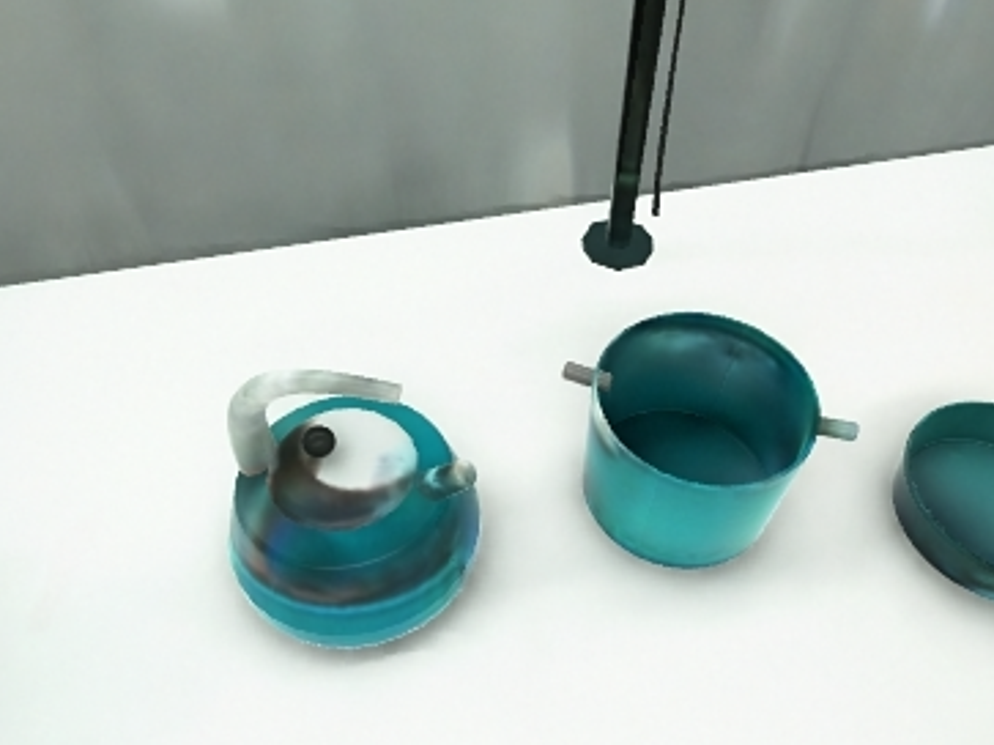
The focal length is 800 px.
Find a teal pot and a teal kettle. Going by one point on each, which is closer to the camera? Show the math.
Teal pot: at (746, 412), depth ≈ 43.7 cm
Teal kettle: at (423, 560), depth ≈ 35.1 cm
Comparison: 35.1 < 43.7
Answer: teal kettle
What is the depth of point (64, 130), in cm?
90.0
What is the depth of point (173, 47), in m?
0.888
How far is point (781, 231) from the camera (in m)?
0.576
